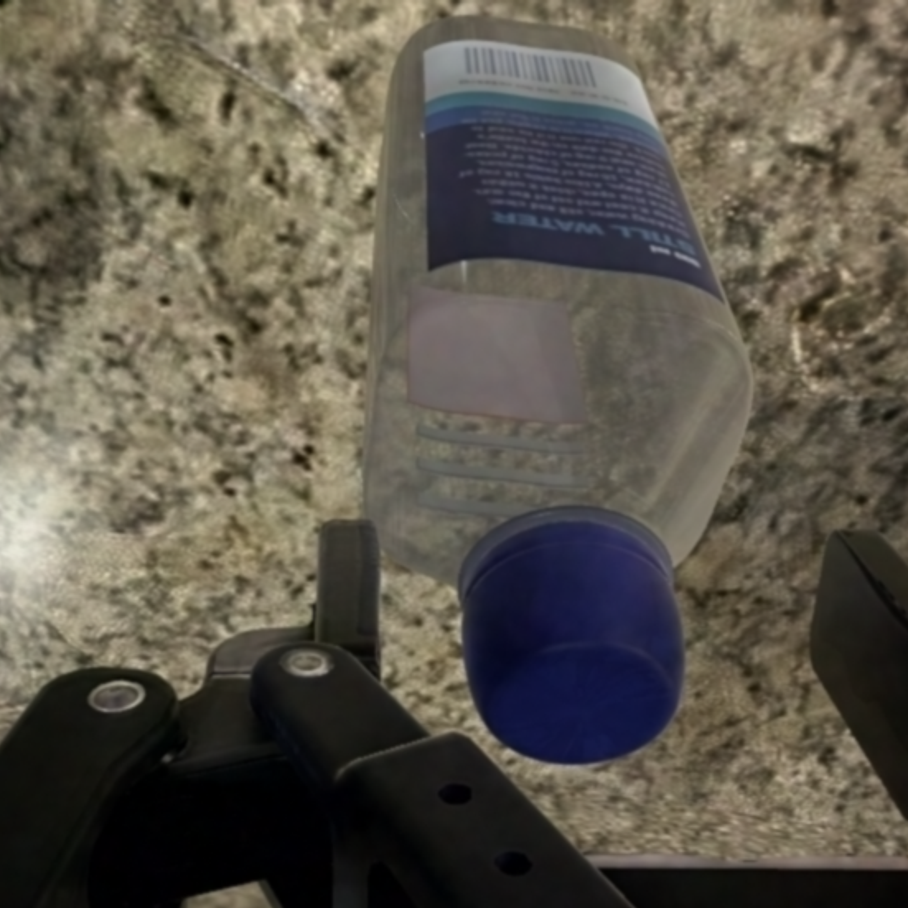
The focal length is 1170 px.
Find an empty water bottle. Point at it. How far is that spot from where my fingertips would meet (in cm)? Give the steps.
Where the fingertips would meet: at (586, 573), depth ≈ 17.1 cm
Empty water bottle: at (485, 389), depth ≈ 17.5 cm
Ahead = object depth - fingertip depth = 17.5 - 17.1 = 0.4 cm
Right of the fingertips ≈ -1.5 cm
Down from the fingertips ≈ -2.7 cm
Total distance = √(ahead² + right² + down²) = √(0.4² + (-1.5)² + (-2.7)²) = 3.1 cm
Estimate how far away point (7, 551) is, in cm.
39.7
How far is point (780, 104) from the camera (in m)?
0.29
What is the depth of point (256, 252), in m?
0.32
